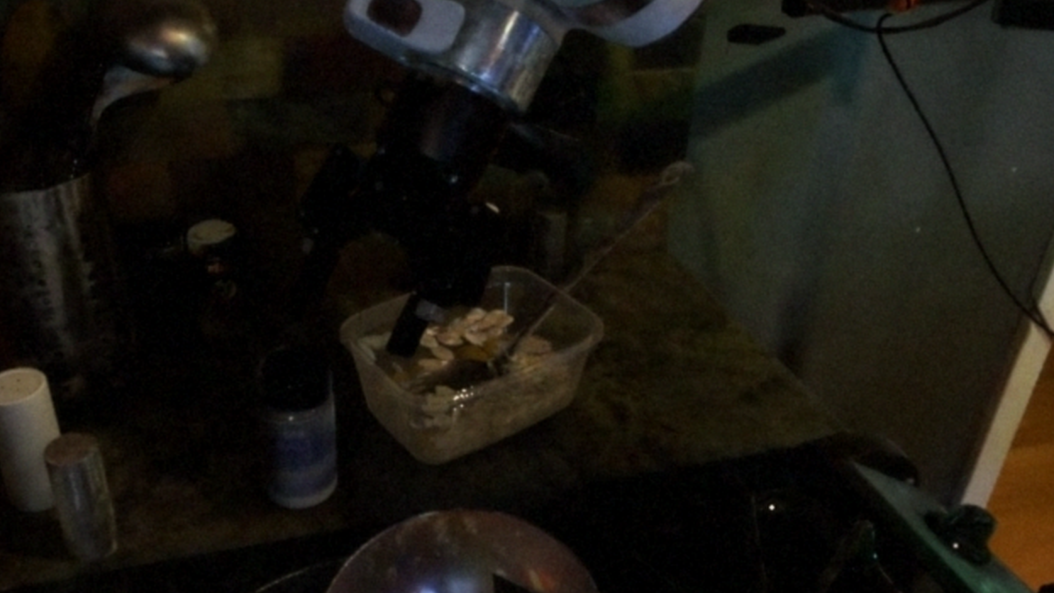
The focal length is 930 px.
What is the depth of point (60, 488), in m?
0.532
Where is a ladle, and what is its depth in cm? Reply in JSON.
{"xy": [139, 17], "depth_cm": 61.2}
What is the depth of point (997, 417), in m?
1.226
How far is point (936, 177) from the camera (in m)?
1.014
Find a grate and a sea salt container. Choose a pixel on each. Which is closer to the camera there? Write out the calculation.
Grate: at (600, 541), depth ≈ 51.9 cm
Sea salt container: at (288, 441), depth ≈ 57.7 cm
Compare the depths: 51.9 < 57.7
Closer to the camera: grate
